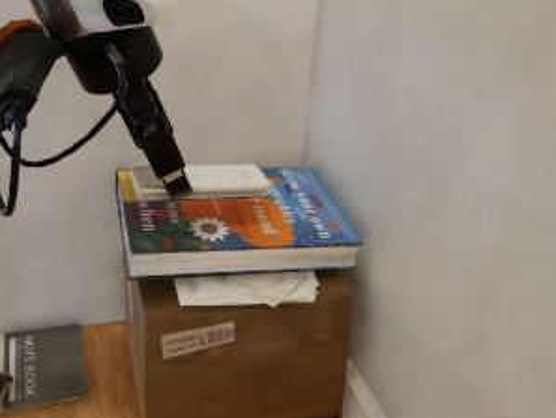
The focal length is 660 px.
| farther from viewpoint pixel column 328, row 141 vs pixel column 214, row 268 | pixel column 328, row 141 |
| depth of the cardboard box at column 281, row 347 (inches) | 25.9 |
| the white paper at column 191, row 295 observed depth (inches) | 24.3 |
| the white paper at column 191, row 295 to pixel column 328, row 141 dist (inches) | 9.8 |
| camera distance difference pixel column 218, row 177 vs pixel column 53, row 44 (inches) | 5.9 |
